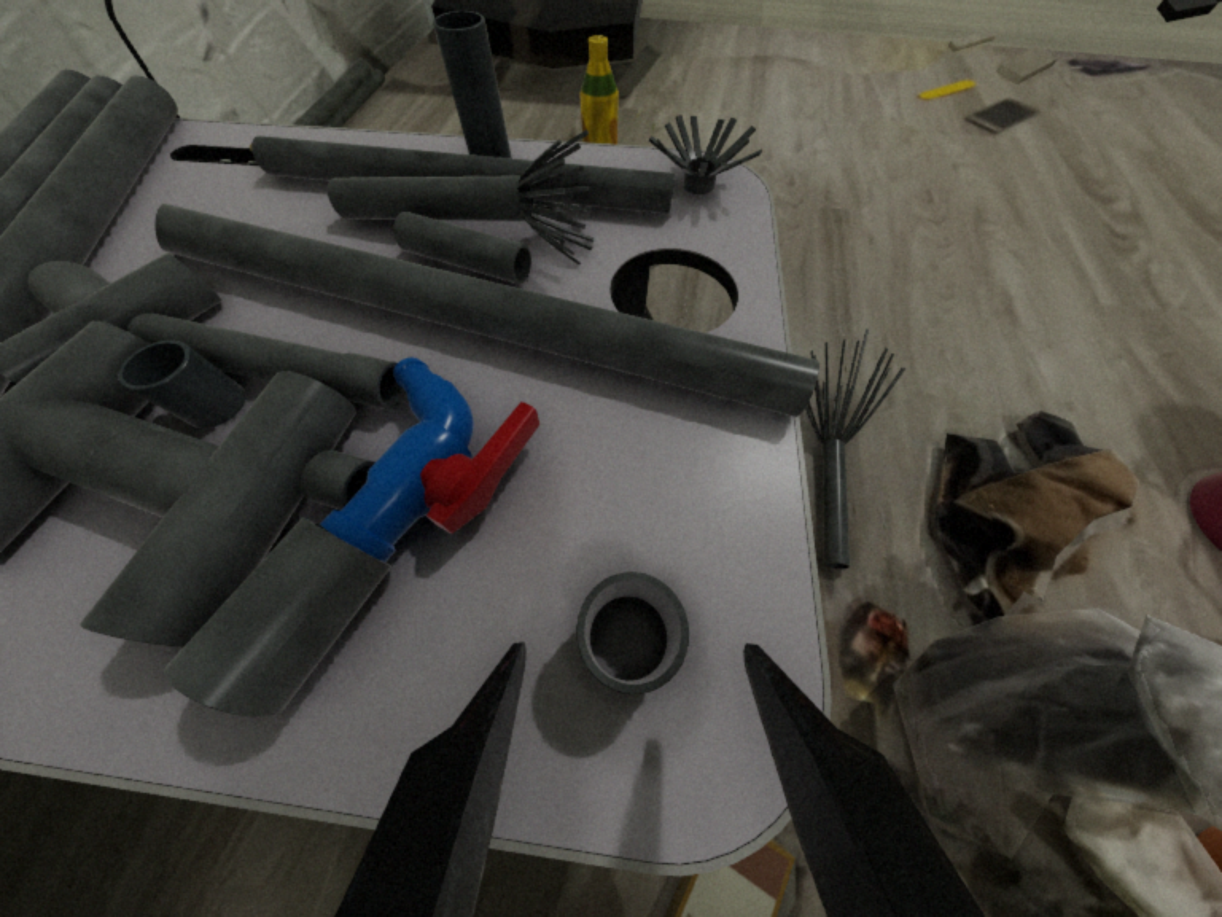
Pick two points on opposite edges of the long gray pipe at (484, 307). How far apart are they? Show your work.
Real size ≈ 2.6 cm
Opposite edges: (478, 334), (490, 281)
Size in the image = √((490 - 478)² + (334 - 281)²) = 54 px
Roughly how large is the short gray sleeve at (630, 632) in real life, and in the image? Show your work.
Real size ≈ 3.3 cm
Opposite edges: (575, 632), (688, 632)
Size in the image = 688 - 575 = 113 px
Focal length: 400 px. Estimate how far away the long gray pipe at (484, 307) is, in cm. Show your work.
Depth = focal length · real size / size in the image = 400 · 2.6 / 54 = 19.3 cm
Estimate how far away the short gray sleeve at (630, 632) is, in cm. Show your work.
Depth = focal length · real size / size in the image = 400 · 3.3 / 113 = 11.7 cm
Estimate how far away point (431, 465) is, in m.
0.149
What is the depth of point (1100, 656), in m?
0.294
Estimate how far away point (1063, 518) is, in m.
0.360
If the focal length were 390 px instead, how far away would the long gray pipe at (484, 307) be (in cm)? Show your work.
Depth = focal length · real size / size in the image = 390 · 2.6 / 54 = 18.8 cm
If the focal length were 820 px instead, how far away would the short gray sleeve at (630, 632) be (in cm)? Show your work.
Depth = focal length · real size / size in the image = 820 · 3.3 / 113 = 23.9 cm
